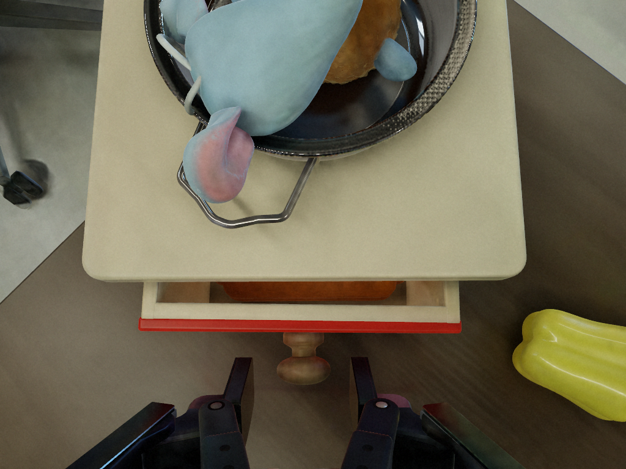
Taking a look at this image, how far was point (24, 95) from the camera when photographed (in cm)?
104.9

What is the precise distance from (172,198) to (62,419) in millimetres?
165

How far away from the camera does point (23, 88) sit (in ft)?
3.452

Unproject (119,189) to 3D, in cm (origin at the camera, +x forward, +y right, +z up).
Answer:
(17.2, -6.7, 1.6)

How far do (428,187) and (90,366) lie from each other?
20.5cm

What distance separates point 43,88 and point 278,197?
108.4 cm

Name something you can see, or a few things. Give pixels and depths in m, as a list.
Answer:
- yellow toy bell pepper (561,341): 0.233 m
- plush toy (334,42): 0.126 m

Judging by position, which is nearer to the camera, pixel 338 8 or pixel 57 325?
pixel 338 8

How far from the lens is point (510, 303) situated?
27.3 centimetres

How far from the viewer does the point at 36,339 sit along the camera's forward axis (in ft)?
0.888

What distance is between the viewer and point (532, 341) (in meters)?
0.242

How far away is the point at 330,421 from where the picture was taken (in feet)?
0.857

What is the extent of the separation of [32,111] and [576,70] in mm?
1063

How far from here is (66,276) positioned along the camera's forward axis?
0.277 metres

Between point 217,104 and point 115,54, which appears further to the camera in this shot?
point 115,54

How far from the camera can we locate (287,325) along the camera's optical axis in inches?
6.94

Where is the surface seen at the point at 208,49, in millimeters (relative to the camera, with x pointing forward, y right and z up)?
(127, -26, 47)

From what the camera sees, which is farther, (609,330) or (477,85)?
(609,330)
